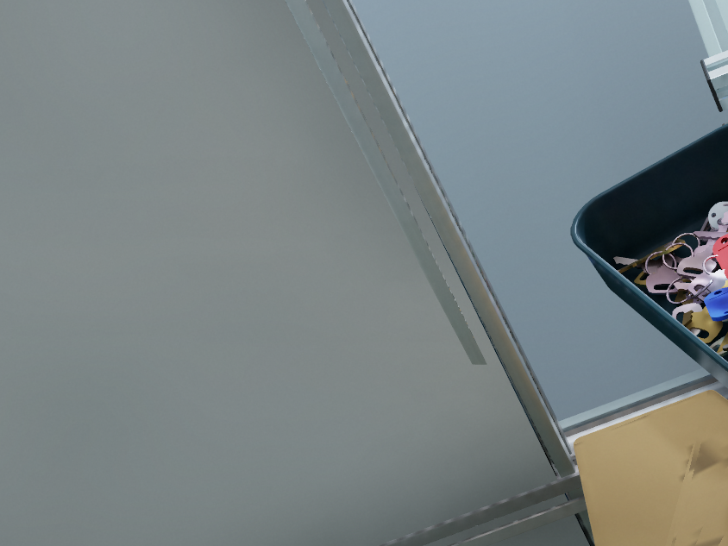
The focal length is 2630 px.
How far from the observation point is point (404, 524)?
168.8 centimetres

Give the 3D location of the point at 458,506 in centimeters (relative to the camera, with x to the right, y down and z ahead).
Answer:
(6.0, 14.9, 168.3)

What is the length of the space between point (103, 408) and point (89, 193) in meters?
0.157

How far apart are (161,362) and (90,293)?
6.7cm

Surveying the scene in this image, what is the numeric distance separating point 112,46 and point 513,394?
0.348 metres

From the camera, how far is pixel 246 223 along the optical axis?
1.552m

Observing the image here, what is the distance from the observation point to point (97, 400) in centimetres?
161.8

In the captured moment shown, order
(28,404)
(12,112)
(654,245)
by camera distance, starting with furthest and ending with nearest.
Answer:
1. (654,245)
2. (28,404)
3. (12,112)

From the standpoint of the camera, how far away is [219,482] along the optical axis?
5.446ft

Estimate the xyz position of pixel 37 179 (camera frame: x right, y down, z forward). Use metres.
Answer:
(-0.190, -0.054, 1.525)

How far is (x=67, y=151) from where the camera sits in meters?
1.516

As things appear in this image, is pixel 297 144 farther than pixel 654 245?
No

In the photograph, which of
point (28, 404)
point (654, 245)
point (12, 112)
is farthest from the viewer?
point (654, 245)

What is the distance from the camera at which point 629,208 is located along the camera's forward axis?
5.913 feet

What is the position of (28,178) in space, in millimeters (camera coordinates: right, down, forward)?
(-196, -55, 1525)

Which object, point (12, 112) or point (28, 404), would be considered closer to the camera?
point (12, 112)

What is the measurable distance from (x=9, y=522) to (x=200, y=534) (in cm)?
12.2

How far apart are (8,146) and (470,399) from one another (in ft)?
1.100

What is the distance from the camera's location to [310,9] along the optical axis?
1.473 meters

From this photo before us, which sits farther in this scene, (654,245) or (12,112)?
(654,245)

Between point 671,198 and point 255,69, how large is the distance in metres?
0.421

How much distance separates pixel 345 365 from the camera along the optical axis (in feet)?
5.297

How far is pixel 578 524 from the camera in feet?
5.569
